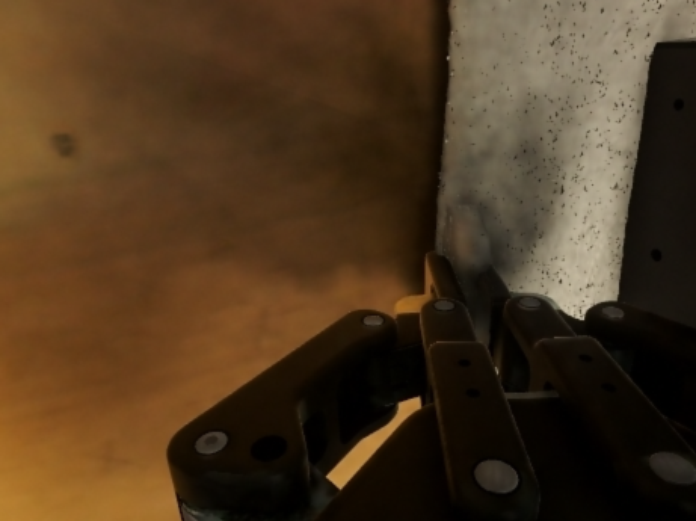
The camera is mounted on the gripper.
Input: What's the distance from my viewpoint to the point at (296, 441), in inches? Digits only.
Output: 3.2
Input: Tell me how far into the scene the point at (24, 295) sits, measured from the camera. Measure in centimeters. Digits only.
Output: 14.2
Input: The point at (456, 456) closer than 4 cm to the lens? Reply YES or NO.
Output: NO.
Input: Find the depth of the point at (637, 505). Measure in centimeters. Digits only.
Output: 6.6
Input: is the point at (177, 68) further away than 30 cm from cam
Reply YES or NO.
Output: NO.
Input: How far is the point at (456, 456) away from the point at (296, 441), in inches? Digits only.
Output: 1.0
